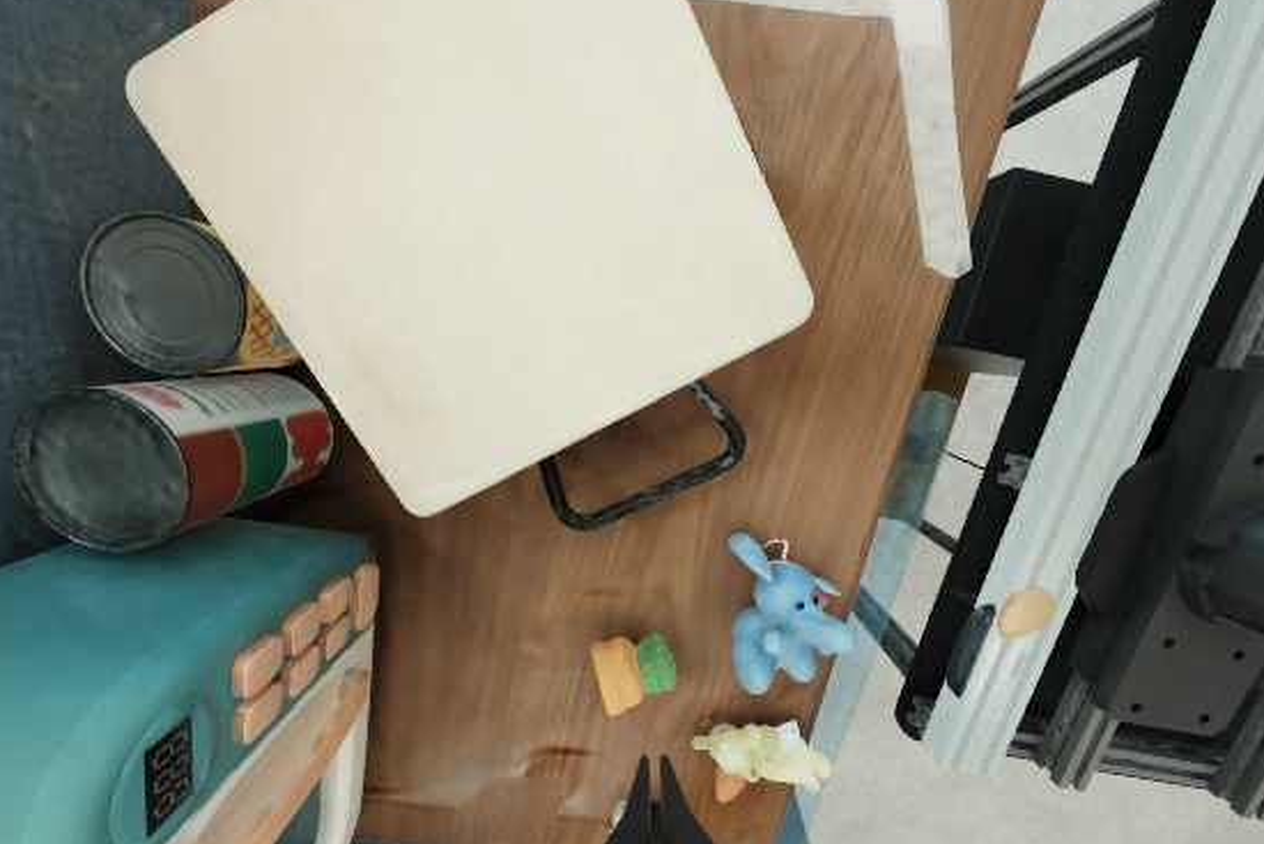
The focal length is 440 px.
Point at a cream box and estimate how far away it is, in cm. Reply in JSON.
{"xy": [568, 277], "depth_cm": 13.1}
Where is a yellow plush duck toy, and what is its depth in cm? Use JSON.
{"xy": [736, 757], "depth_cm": 26.0}
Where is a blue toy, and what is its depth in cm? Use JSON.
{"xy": [798, 599], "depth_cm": 23.1}
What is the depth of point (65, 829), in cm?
11.5
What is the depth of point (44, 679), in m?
0.127
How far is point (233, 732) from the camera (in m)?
0.162
